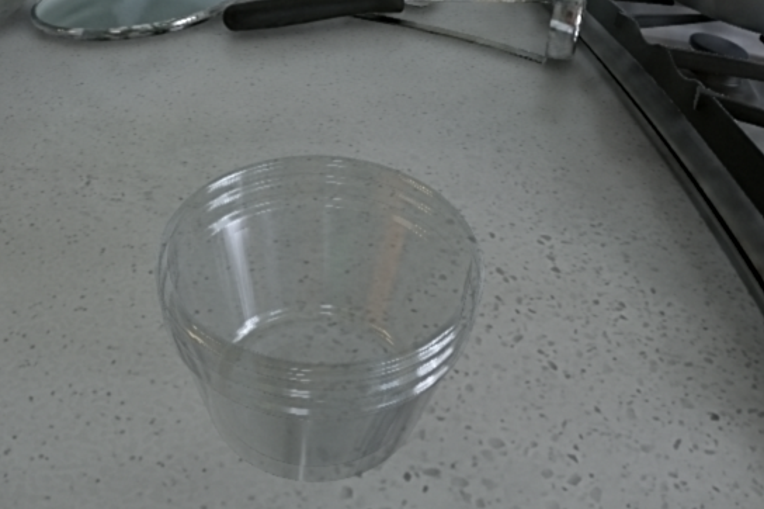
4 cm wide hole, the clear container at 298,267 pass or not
No.

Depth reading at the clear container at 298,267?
The clear container at 298,267 sits about 21.0 cm away.

